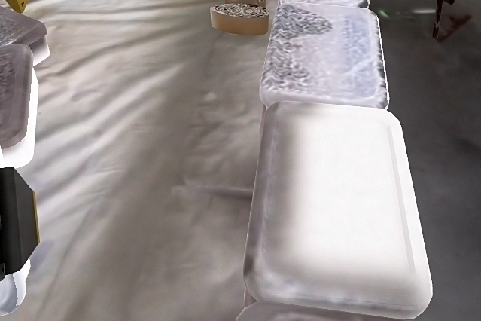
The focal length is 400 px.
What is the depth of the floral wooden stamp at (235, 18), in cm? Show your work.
Actual span: about 8.4 cm
Endpoints: (210, 16), (268, 21)
Span in the image = sqrt((268 - 210)^2 + (21 - 16)^2) = 58 px
Distance = focal length * actual span / span in the image = 400 * 8.4 / 58 = 57.9 cm
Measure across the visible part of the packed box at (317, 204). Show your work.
Actual span: about 9.0 cm
Endpoints: (253, 196), (419, 217)
Span in the image = sqrt((419 - 253)^2 + (217 - 196)^2) = 167 px
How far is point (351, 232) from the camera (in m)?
0.209
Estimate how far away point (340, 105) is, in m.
0.274
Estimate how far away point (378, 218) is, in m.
0.215
